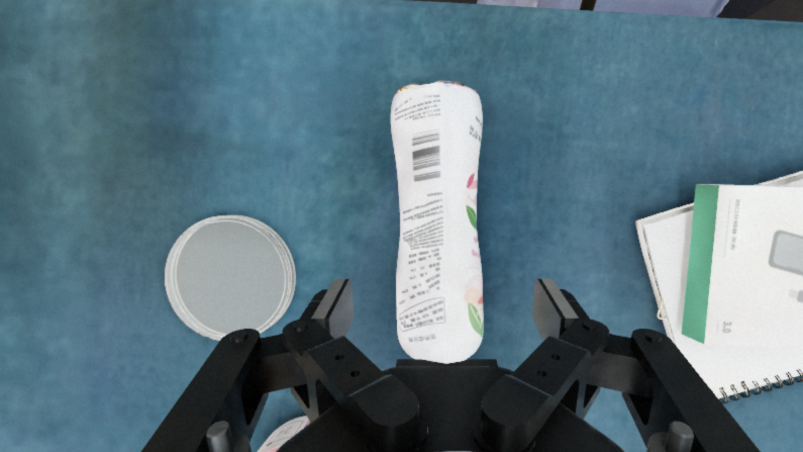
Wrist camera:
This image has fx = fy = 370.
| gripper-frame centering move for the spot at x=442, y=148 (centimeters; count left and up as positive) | (-0.1, +6.1) |
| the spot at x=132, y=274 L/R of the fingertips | left |
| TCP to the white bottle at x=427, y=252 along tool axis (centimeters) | 6.4 |
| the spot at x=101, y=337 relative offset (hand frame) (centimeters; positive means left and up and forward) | (+27.9, -9.5, +10.3) |
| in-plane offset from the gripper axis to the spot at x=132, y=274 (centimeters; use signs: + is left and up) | (+25.1, -4.5) |
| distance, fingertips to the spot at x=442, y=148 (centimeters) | 9.7 |
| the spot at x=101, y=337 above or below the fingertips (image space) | below |
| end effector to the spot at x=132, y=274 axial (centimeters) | 11.5 |
